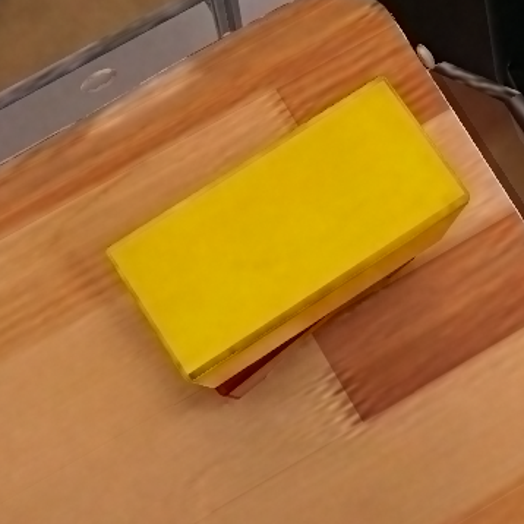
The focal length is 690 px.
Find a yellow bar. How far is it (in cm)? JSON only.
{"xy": [215, 251], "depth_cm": 12.2}
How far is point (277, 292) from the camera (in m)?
0.121
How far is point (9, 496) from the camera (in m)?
0.175
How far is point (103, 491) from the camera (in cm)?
17.5
